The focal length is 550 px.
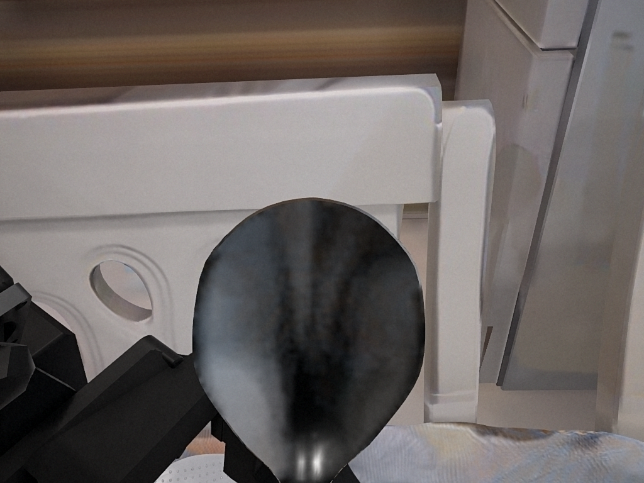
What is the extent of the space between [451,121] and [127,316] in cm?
23.1

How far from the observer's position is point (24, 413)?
0.437 feet

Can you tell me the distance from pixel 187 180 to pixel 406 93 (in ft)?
0.41

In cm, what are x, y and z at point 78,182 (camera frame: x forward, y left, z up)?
(30.2, 13.4, 3.2)

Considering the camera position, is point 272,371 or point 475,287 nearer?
point 272,371

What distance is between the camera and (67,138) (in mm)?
292

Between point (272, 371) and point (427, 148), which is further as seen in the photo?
point (427, 148)

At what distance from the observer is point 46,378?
0.439 ft

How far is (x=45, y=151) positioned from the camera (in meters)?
0.29

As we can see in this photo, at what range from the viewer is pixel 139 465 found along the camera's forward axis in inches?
5.41

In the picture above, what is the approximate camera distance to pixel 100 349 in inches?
14.02

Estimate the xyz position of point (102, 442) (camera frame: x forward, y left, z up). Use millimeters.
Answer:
(139, 56, -51)

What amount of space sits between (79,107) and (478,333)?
10.35 inches

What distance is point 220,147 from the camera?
29.2cm

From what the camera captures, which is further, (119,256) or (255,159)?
(119,256)

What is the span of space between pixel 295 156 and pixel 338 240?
0.22 metres

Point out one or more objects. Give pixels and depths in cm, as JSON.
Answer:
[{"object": "silver spoon", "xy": [331, 277], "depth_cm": 8.1}]

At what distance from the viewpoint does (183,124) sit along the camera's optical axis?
0.946 feet
